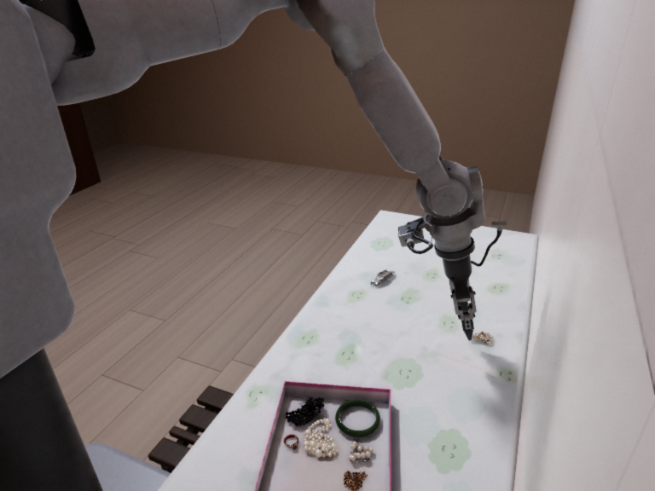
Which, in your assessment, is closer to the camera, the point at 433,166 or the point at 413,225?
the point at 433,166

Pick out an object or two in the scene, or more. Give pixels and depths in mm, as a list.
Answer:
- green jade bangle (351, 432): 763 mm
- white pearl necklace (314, 447): 742 mm
- black bead necklace (315, 408): 809 mm

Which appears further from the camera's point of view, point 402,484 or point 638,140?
point 402,484

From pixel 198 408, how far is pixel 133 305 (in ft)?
2.930

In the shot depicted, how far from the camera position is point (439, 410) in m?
0.817

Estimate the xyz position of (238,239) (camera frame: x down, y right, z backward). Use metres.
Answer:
(-0.034, -0.476, -2.497)

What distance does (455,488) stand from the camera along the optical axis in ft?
2.263

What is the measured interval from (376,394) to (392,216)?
0.775 m

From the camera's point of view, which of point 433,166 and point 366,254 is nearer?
point 433,166

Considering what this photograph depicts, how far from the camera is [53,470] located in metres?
0.594

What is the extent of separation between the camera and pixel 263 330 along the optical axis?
6.000 ft

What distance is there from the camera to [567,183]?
787 millimetres

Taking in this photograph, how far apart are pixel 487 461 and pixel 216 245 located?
192.8cm

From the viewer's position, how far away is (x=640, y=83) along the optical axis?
0.356m

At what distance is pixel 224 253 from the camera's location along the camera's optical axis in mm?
2364

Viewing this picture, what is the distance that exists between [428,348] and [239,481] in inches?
17.57

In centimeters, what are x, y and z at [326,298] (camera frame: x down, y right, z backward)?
(12.7, -0.3, -111.6)

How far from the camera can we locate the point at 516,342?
0.966 metres
